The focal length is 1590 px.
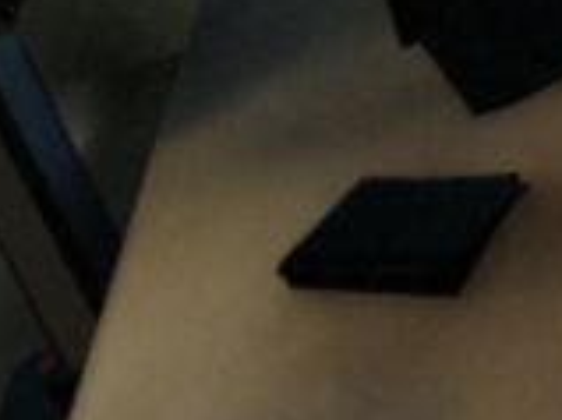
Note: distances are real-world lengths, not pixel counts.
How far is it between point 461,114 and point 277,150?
199 millimetres

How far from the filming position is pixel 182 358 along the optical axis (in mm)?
1421

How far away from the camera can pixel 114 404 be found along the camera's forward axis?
1.40m

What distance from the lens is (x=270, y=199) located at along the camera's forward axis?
1.59 meters

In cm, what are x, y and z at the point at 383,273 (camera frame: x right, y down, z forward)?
(8.6, 5.4, 135.7)

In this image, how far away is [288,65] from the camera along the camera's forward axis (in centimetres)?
182.2

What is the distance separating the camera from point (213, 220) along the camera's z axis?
159.8cm

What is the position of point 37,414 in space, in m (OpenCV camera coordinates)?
(-0.345, 0.290, 2.238)

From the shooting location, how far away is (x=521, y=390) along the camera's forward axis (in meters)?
1.23

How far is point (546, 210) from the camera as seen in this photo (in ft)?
4.63

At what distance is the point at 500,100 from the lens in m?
1.58

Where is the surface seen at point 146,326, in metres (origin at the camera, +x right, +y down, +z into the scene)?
(-0.125, 0.109, 1.483)

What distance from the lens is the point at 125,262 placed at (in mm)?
1592
